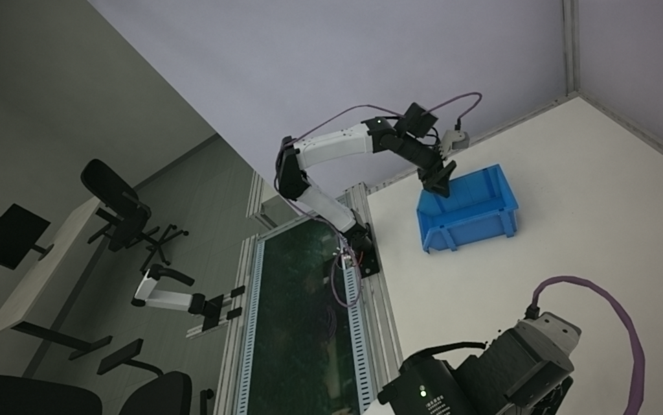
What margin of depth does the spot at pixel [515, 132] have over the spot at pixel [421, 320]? ~202 millimeters
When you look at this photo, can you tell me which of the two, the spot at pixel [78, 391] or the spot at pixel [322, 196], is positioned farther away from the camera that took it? the spot at pixel [78, 391]
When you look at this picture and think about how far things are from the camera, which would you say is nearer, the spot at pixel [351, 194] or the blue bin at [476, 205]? the blue bin at [476, 205]
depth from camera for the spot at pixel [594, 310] ~614 millimeters
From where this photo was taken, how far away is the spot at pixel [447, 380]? ~299 millimeters
